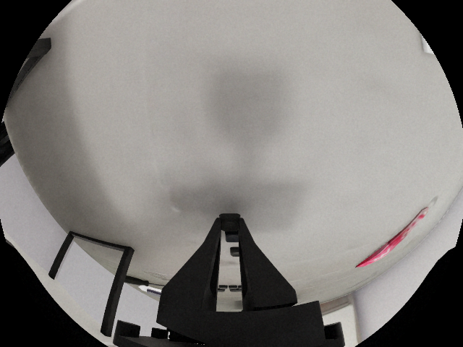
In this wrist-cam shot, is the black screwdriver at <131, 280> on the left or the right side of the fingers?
Left.
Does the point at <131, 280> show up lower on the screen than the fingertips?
Yes.
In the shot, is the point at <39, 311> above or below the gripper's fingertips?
Below.
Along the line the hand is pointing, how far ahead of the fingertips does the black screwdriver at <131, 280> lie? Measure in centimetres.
0.7 centimetres.
